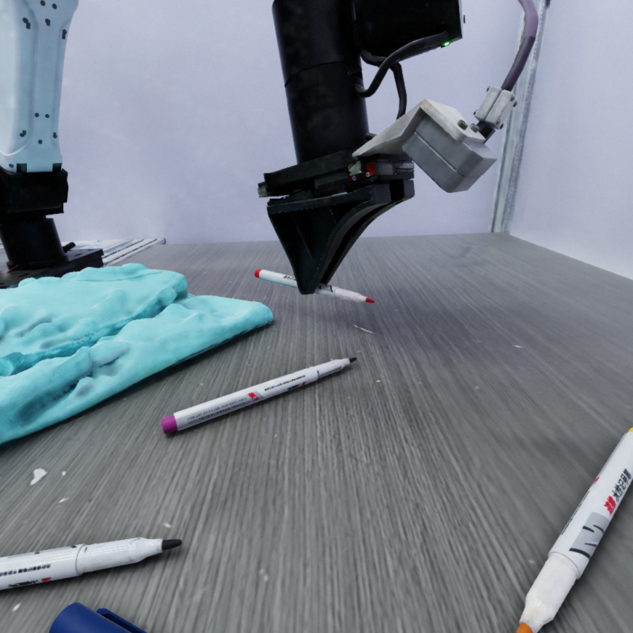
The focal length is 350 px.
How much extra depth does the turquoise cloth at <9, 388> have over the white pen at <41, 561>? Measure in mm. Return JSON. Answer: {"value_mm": 66}
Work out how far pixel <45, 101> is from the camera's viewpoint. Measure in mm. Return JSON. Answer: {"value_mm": 372}
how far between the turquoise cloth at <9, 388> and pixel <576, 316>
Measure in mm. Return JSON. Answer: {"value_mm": 433}
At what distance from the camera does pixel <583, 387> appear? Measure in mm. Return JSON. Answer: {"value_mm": 231}
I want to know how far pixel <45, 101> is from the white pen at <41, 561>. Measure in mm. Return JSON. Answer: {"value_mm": 443}
